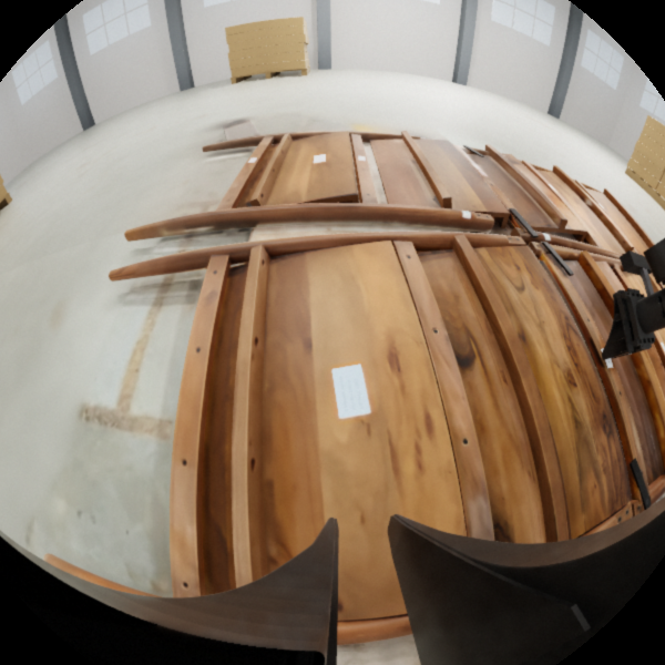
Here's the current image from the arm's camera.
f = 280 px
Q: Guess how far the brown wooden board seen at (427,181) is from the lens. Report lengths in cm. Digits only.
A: 64
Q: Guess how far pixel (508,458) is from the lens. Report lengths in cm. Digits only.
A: 28
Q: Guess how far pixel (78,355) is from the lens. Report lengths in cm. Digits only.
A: 40
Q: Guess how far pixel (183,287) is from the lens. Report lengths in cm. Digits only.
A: 49
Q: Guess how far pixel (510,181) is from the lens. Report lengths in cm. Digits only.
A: 71
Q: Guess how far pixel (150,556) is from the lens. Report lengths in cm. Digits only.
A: 23
